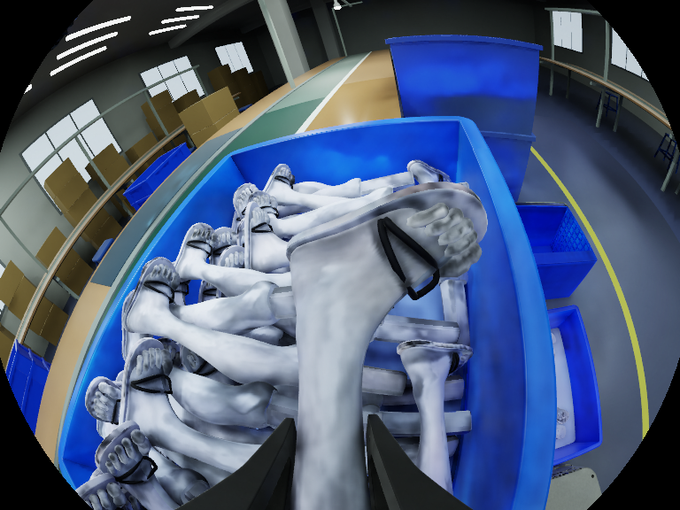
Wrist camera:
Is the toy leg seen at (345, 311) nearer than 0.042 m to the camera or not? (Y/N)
N
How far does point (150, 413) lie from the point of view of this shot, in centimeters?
about 11.5 cm
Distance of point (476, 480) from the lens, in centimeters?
about 10.7 cm
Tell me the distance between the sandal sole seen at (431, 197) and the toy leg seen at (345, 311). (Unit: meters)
about 0.052 m
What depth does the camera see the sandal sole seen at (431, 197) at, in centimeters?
about 8.4 cm
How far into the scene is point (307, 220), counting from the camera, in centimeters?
about 27.3 cm
